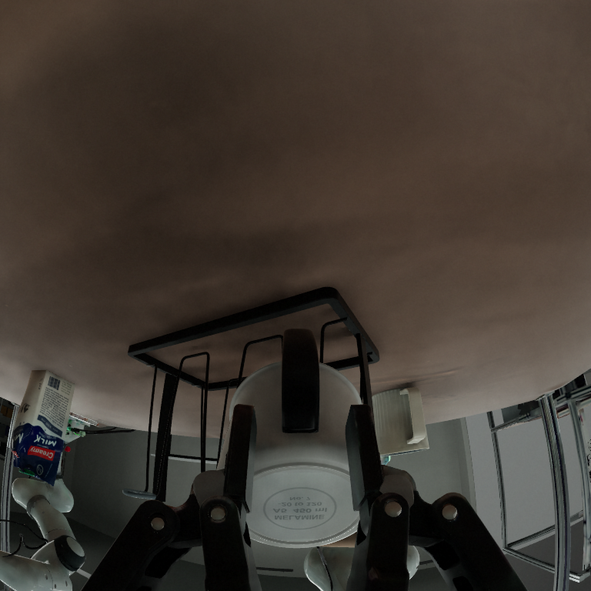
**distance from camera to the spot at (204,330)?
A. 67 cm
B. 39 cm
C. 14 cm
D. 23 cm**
D

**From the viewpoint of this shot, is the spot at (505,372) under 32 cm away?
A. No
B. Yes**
A

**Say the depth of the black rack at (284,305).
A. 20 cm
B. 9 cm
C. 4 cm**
A

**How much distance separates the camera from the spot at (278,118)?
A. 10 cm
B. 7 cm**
A

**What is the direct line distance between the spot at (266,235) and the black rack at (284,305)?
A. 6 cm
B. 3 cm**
A

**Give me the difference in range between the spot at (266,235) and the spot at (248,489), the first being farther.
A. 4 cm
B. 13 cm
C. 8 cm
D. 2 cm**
C

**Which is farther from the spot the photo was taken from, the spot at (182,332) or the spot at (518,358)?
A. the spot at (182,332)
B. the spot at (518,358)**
B

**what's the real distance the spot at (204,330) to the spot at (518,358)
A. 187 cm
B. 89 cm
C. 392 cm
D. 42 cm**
D

